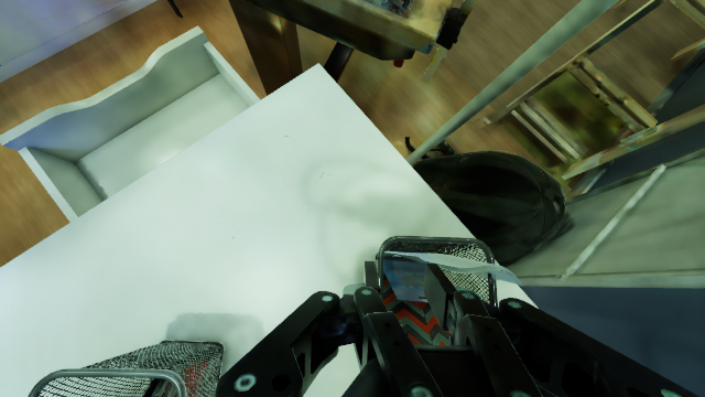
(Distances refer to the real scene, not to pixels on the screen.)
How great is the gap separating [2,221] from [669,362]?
6.341 feet

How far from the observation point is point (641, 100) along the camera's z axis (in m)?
1.34

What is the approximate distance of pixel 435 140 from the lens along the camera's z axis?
19.11 inches

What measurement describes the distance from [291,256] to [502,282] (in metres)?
0.27

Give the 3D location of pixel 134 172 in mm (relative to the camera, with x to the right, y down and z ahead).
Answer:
(-383, -46, 443)

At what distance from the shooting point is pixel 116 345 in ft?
0.87

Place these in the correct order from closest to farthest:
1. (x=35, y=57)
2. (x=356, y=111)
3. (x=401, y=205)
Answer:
(x=401, y=205) → (x=356, y=111) → (x=35, y=57)

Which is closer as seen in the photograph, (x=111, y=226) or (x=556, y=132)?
(x=111, y=226)

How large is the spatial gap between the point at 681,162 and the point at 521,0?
139.1 cm

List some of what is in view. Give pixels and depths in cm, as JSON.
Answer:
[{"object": "mesh basket", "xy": [193, 347], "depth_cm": 24.6}, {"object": "translucent plastic packet", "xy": [475, 265], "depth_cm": 17.8}]

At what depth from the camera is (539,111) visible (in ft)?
4.05

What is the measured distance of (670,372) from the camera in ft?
1.42

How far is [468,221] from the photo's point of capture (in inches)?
28.67

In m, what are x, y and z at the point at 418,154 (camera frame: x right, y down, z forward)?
(0.146, -0.097, 0.560)

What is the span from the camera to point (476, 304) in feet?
0.36

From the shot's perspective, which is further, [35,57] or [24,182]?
[35,57]

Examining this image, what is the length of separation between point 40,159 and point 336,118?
1.461ft

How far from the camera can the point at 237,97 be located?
49.2 cm
